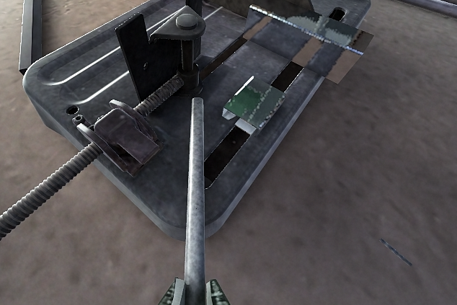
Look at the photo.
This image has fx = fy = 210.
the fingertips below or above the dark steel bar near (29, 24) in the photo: below
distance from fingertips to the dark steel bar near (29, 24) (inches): 17.5
